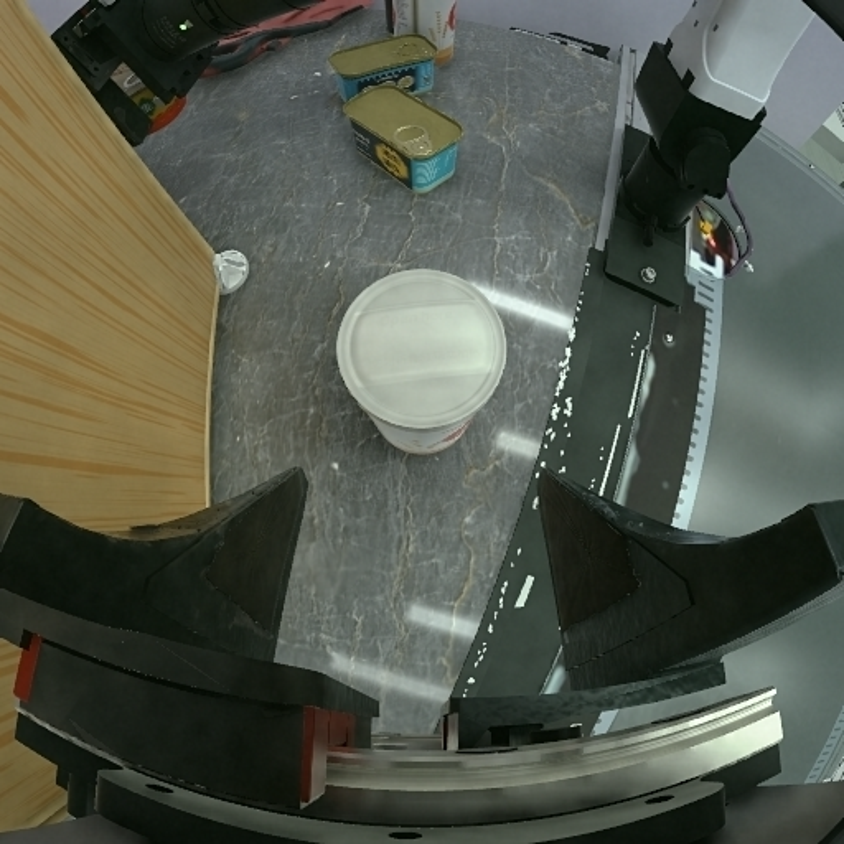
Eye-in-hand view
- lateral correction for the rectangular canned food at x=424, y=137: Right by 1 millimetre
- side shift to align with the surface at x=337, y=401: Left by 57 millimetres
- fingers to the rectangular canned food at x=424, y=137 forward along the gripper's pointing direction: 246 millimetres
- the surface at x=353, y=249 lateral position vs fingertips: Left by 52 millimetres
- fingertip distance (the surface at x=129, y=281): 175 millimetres
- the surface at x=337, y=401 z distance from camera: 277 millimetres
